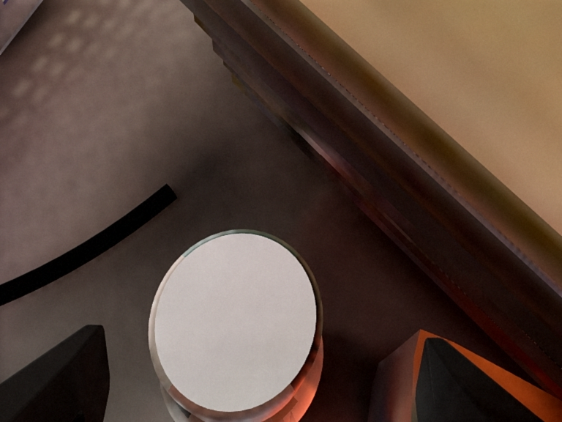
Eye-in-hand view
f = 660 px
Between point [62, 14] and point [230, 307], the lens is nearest to point [230, 307].
Point [116, 31] has a depth from the camera of 22.2 centimeters.
The z-distance from the camera to point [355, 225] is 20.1 centimeters.
The segment joining point [355, 225] and point [244, 120] has a length of 4.9 centimeters.
Looking through the camera, point [244, 120] is about 21.2 centimeters away.
The image puts point [393, 127] at a depth of 6.6 centimeters.
Looking through the camera, point [115, 288] is about 19.2 centimeters away.
